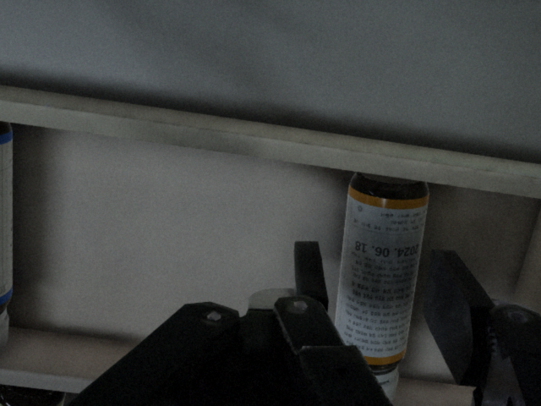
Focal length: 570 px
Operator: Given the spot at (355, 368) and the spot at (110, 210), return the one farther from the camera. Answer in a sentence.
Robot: Comparing the spot at (110, 210) and the spot at (355, 368), the more distant object is the spot at (110, 210).
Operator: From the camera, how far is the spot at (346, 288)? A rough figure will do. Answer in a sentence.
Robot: The distance from the camera to the spot at (346, 288) is 18cm.
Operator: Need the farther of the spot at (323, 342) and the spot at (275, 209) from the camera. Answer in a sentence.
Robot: Of the two, the spot at (323, 342) and the spot at (275, 209), the farther is the spot at (275, 209).
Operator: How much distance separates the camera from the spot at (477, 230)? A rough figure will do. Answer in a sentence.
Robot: The spot at (477, 230) is at a depth of 19cm.
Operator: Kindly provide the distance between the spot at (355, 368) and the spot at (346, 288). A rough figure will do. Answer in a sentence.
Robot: The direct distance between the spot at (355, 368) and the spot at (346, 288) works out to 8cm.
